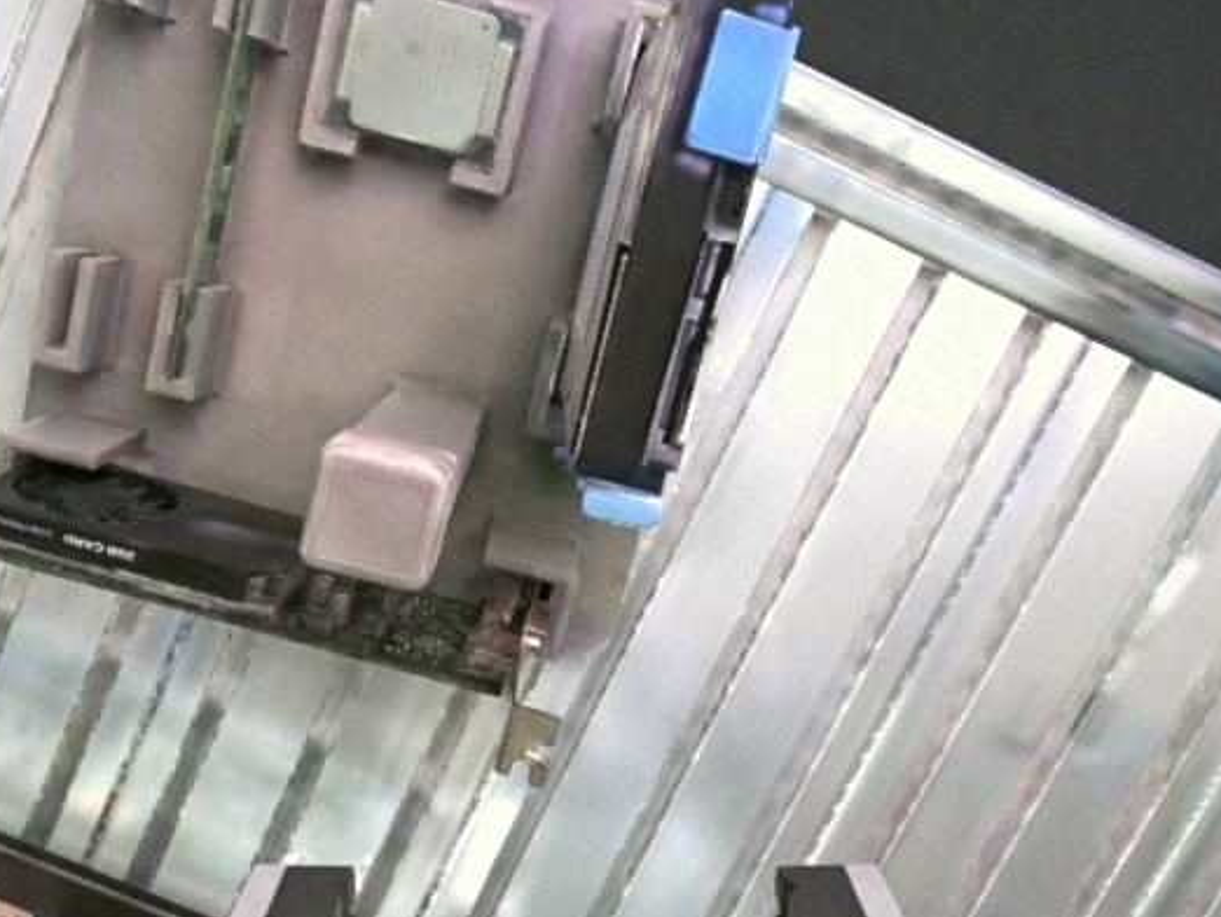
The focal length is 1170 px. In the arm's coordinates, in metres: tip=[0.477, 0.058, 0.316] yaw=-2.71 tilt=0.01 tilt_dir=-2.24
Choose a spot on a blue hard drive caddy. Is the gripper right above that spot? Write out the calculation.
Blue hard drive caddy: pixel (716, 150)
Going straight down, the gripper lands at: (561, 531)
Gap right in the picture ≈ 0.029 m
Gap up in the picture ≈ 0.115 m
Picture right, in the arm's axes = (cos(yaw), sin(yaw)) = (cos(-2.71), sin(-2.71)) = (-0.908, -0.418)
Picture up, in the arm's axes = (-sin(yaw), cos(yaw)) = (0.418, -0.908)
Move = gap right × picture right + gap up × picture up = 0.029 × (-0.908, -0.418) + 0.115 × (0.418, -0.908) = (0.022, -0.117) m
Goal = tip + move = (0.477, 0.058) + (0.022, -0.117) = (0.499, -0.059) m
Distance to move = √(0.022² + (-0.117)²) = 0.119 m
Lined up (within 0.02 m)? 0.119 ≥ 0.02, so no
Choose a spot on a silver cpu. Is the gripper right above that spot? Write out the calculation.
Silver cpu: pixel (445, 50)
Going straight down, the gripper lands at: (561, 531)
Gap right in the picture ≈ -0.036 m
Gap up in the picture ≈ 0.154 m
Picture right, in the arm's axes = (cos(yaw), sin(yaw)) = (cos(-2.71), sin(-2.71)) = (-0.908, -0.418)
Picture up, in the arm's axes = (-sin(yaw), cos(yaw)) = (0.418, -0.908)
Move = gap right × picture right + gap up × picture up = -0.036 × (-0.908, -0.418) + 0.154 × (0.418, -0.908) = (0.097, -0.125) m
Goal = tip + move = (0.477, 0.058) + (0.097, -0.125) = (0.574, -0.067) m
Distance to move = √(0.097² + (-0.125)²) = 0.158 m
Lined up (within 0.02 m)? 0.158 ≥ 0.02, so no
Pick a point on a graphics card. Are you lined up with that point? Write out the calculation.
Graphics card: pixel (286, 597)
Going straight down, the gripper lands at: (561, 531)
Gap right in the picture ≈ -0.079 m
Gap up in the picture ≈ -0.002 m
Picture right, in the arm's axes = (cos(yaw), sin(yaw)) = (cos(-2.71), sin(-2.71)) = (-0.908, -0.418)
Picture up, in the arm's axes = (-sin(yaw), cos(yaw)) = (0.418, -0.908)
Move = gap right × picture right + gap up × picture up = -0.079 × (-0.908, -0.418) + (-0.002) × (0.418, -0.908) = (0.071, 0.035) m
Goal = tip + move = (0.477, 0.058) + (0.071, 0.035) = (0.548, 0.093) m
Distance to move = √(0.071² + 0.035²) = 0.079 m
Lined up (within 0.02 m)? 0.079 ≥ 0.02, so no
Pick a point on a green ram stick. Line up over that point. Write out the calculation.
Green ram stick: pixel (237, 94)
Going straight down, the gripper lands at: (561, 531)
Gap right in the picture ≈ -0.098 m
Gap up in the picture ≈ 0.141 m
Picture right, in the arm's axes = (cos(yaw), sin(yaw)) = (cos(-2.71), sin(-2.71)) = (-0.908, -0.418)
Picture up, in the arm's axes = (-sin(yaw), cos(yaw)) = (0.418, -0.908)
Move = gap right × picture right + gap up × picture up = -0.098 × (-0.908, -0.418) + 0.141 × (0.418, -0.908) = (0.148, -0.087) m
Goal = tip + move = (0.477, 0.058) + (0.148, -0.087) = (0.625, -0.029) m
Distance to move = √(0.148² + (-0.087)²) = 0.172 m
Lined up before moving (within 0.02 m)? 0.172 ≥ 0.02, so no
